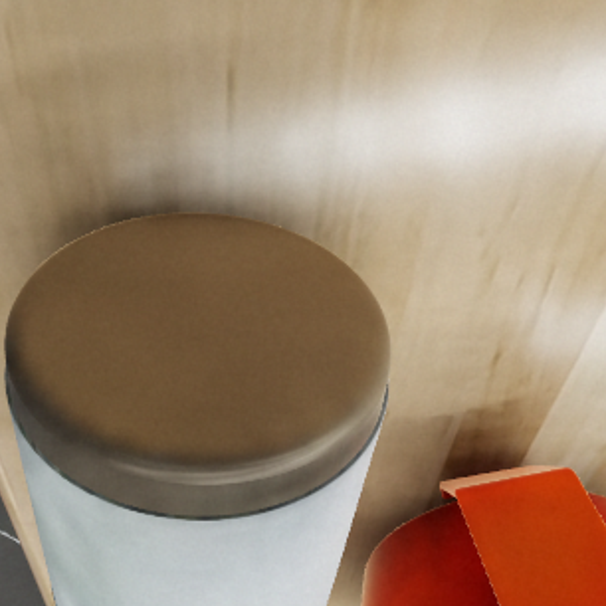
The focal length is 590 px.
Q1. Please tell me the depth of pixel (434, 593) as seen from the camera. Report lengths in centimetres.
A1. ~19.0 centimetres.

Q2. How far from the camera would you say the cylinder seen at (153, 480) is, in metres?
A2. ~0.078 metres.

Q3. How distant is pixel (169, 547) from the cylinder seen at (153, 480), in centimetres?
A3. ~1.5 centimetres.

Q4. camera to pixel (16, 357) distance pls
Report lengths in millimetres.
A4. ~87 millimetres.

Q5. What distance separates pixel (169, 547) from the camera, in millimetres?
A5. ~86 millimetres.

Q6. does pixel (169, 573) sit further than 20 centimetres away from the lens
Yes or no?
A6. No.

